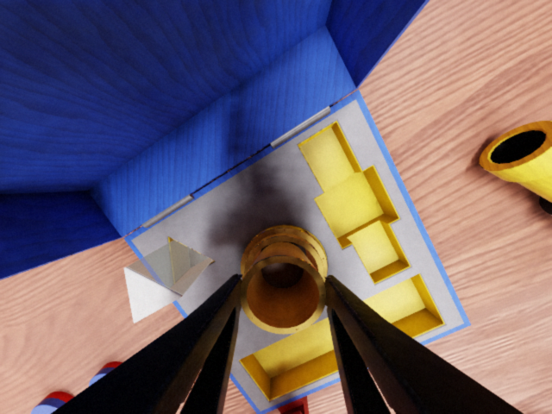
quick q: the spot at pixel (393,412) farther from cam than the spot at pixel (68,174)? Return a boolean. True
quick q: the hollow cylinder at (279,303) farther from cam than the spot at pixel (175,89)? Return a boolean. True
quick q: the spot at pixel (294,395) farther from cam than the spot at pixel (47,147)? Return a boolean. True
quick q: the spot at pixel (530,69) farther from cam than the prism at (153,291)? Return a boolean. True
